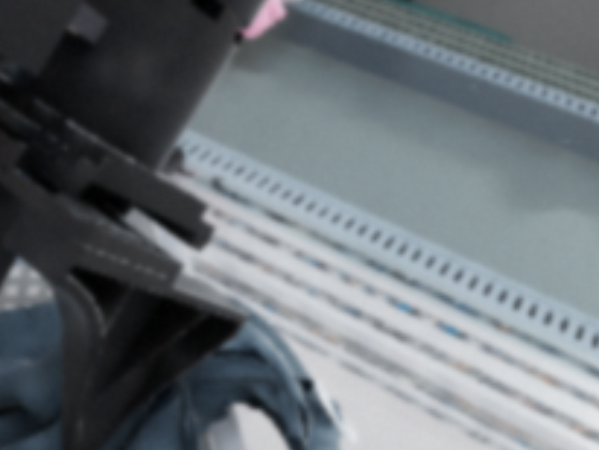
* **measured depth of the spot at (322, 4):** 105.3 cm
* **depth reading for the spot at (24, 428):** 36.1 cm
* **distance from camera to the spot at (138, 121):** 25.1 cm
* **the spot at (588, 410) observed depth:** 57.2 cm
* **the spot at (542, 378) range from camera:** 59.6 cm
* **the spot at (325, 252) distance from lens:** 64.0 cm
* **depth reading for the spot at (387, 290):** 62.1 cm
